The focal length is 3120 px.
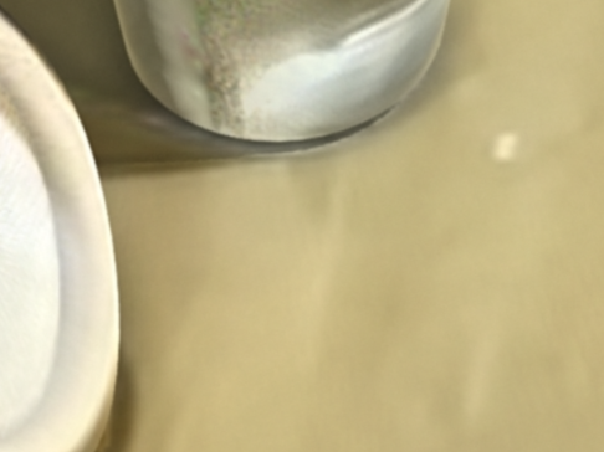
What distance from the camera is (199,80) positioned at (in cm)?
40.0

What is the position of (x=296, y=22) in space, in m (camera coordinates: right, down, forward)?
(-0.001, -0.025, 0.386)

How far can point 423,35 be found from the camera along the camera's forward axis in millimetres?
404

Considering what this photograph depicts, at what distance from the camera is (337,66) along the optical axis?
39.5 cm

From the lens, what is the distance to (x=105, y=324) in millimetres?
375

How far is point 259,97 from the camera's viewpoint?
0.40 m

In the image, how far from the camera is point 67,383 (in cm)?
36.9

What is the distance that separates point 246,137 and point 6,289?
56mm

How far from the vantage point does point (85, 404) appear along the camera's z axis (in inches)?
14.46

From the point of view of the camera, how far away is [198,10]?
0.39 m

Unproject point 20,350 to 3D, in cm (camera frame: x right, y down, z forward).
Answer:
(-3.3, 1.4, 36.1)

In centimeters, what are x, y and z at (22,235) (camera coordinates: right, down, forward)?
(-3.3, 0.1, 36.8)

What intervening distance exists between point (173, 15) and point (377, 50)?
2.7 centimetres

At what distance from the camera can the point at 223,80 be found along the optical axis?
39.7 cm
